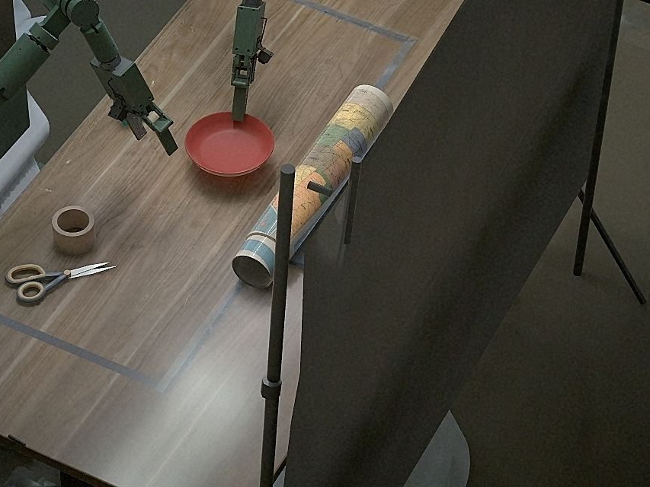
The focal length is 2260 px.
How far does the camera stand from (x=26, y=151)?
4.700 meters

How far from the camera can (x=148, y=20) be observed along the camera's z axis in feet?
19.539

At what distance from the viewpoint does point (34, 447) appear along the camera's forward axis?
12.812 feet

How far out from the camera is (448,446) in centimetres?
487.5

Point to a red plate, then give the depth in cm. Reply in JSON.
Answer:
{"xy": [220, 138], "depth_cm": 438.7}

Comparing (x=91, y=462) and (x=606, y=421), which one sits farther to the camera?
(x=606, y=421)

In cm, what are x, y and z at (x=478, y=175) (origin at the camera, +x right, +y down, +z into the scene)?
(28.0, -12.5, 413.9)

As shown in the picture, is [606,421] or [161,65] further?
[606,421]

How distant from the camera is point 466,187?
4.092 m

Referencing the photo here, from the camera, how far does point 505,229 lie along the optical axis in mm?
4509

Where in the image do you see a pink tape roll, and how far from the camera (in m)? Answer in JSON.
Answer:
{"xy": [79, 239], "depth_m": 4.183}

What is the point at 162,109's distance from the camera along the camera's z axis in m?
4.484

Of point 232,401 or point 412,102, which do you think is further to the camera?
point 232,401

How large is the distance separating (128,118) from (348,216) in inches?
35.14

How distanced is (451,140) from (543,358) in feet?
4.711

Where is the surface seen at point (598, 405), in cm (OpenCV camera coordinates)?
(61.9, 36.8, 512.0)

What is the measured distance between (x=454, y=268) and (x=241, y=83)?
0.549 m

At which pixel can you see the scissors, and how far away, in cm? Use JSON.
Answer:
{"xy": [88, 268], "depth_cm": 418.1}

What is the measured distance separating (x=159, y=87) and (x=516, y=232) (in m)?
0.781

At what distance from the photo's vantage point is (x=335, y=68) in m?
4.580
